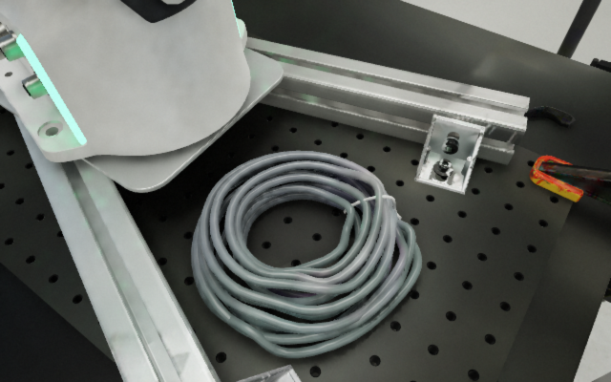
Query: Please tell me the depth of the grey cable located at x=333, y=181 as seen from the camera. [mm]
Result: approx. 317 mm
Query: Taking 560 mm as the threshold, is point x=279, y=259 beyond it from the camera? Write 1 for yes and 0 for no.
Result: 0
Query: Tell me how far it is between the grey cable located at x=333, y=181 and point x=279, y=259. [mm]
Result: approx. 66 mm
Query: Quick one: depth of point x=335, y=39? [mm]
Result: approx. 479 mm
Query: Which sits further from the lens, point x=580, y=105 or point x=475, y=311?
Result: point x=580, y=105
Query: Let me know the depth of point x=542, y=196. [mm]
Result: approx. 338 mm
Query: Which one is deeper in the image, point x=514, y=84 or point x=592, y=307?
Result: point x=514, y=84
